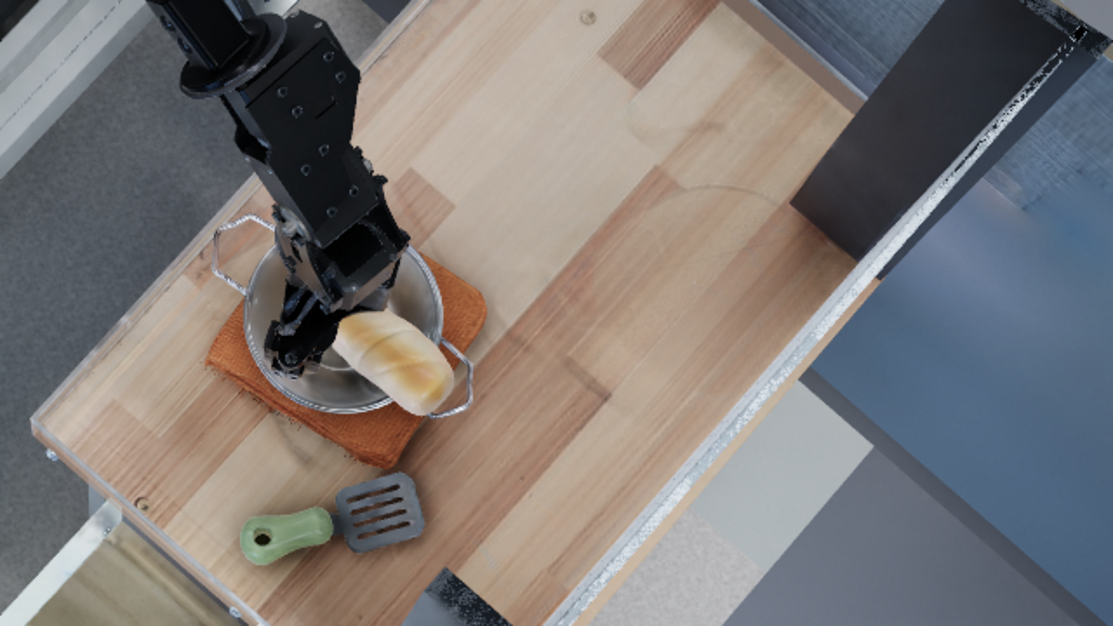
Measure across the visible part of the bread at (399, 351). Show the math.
Real span ≈ 3.3 cm
Edge pixels: (374, 384), (418, 328)
Span in the image = √((418 − 374)² + (384 − 328)²) = 71 px
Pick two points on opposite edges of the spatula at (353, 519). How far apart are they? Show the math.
Real span ≈ 8.8 cm
Edge pixels: (243, 551), (418, 501)
Span in the image = √((418 − 243)² + (551 − 501)²) = 182 px
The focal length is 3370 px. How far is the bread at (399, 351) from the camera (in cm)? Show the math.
Depth = focal length × real span / span in the image = 3370 × 3.3 / 71 = 156.6 cm
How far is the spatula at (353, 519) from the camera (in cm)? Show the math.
Depth = focal length × real span / span in the image = 3370 × 8.8 / 182 = 162.9 cm
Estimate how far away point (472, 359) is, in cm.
164.5
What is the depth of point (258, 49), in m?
1.348
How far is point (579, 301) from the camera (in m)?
1.658
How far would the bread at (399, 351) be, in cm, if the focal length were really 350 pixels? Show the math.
Depth = focal length × real span / span in the image = 350 × 3.3 / 71 = 16.3 cm
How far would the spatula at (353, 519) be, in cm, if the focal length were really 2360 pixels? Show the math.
Depth = focal length × real span / span in the image = 2360 × 8.8 / 182 = 114.1 cm
